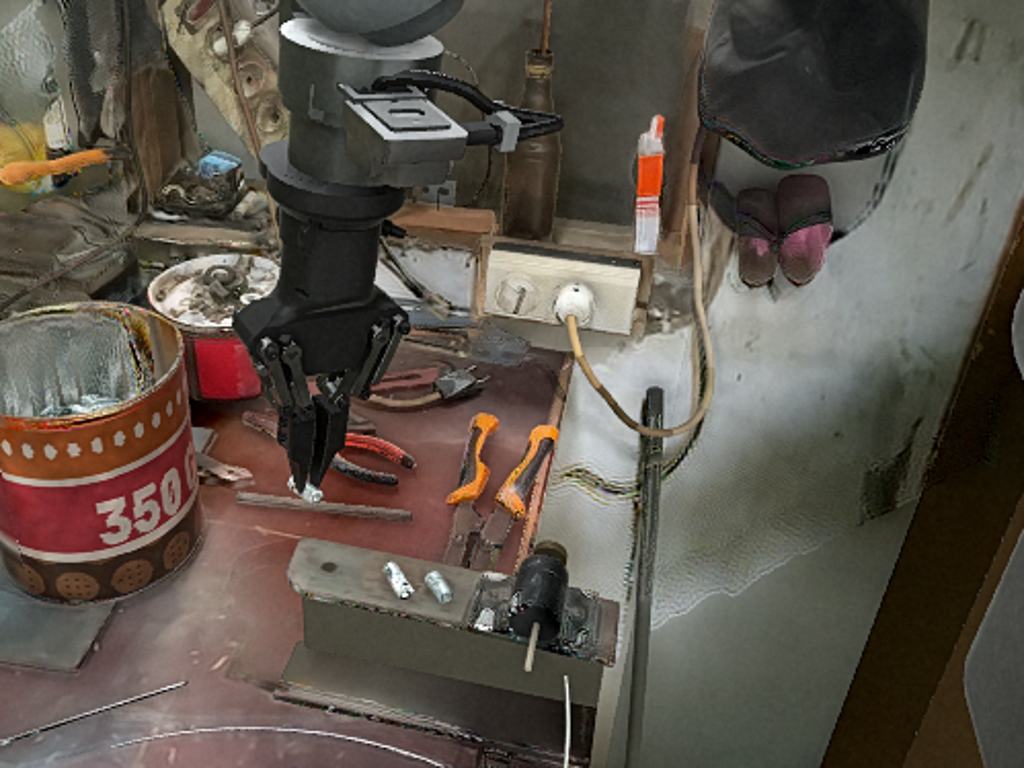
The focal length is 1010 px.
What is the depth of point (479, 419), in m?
0.87
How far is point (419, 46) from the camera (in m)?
0.47
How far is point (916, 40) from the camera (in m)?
0.70
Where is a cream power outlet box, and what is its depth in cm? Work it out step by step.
Location: (524, 274)
Opposite edges: (480, 273), (648, 296)
Apparent size = sqrt((648 - 480)^2 + (296 - 273)^2) = 170 px
Actual size: about 15.9 cm
Depth = focal length * actual size / apparent size = 1010 * 15.9 / 170 = 94.5 cm
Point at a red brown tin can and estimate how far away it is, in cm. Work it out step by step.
Location: (87, 547)
Opposite edges: (59, 304), (96, 603)
Apparent size = sqrt((96 - 59)^2 + (603 - 304)^2) = 301 px
Actual size: about 21.6 cm
Depth = focal length * actual size / apparent size = 1010 * 21.6 / 301 = 72.5 cm
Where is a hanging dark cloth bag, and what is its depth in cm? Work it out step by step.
Location: (784, 54)
Opposite edges: (699, 58), (927, 58)
Apparent size = 927 - 699 = 228 px
Actual size: about 15.7 cm
Depth = focal length * actual size / apparent size = 1010 * 15.7 / 228 = 69.5 cm
